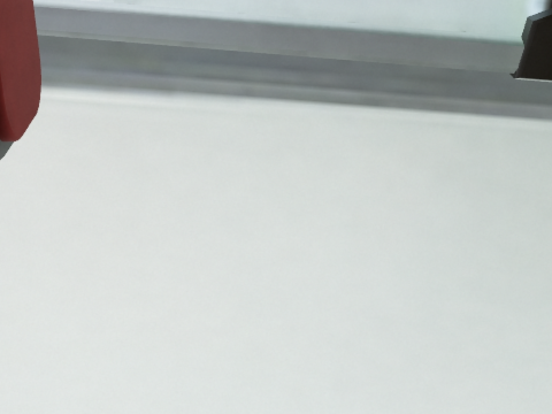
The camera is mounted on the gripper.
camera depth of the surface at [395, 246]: 286 millimetres
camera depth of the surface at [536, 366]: 304 millimetres
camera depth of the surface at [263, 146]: 273 millimetres
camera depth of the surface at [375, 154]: 274 millimetres
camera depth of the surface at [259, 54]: 261 millimetres
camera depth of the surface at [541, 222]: 283 millimetres
